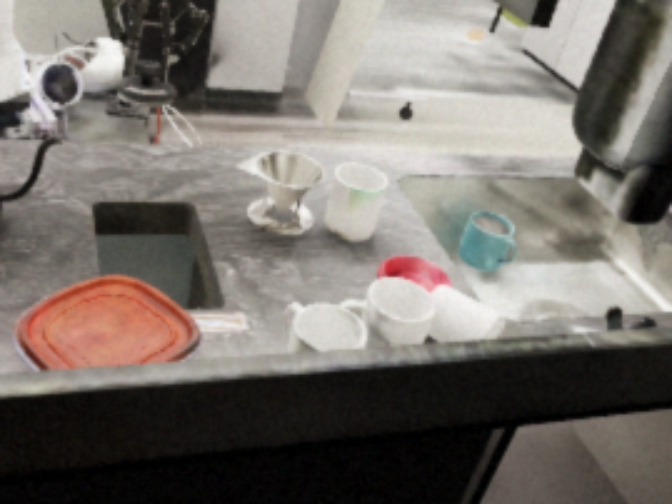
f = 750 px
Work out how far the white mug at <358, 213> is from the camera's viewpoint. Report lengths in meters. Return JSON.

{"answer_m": 1.08}

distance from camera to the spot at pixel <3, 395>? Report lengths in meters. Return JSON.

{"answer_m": 0.63}

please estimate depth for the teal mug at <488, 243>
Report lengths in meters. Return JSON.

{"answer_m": 1.35}

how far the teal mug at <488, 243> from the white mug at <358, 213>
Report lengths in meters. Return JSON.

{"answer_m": 0.36}

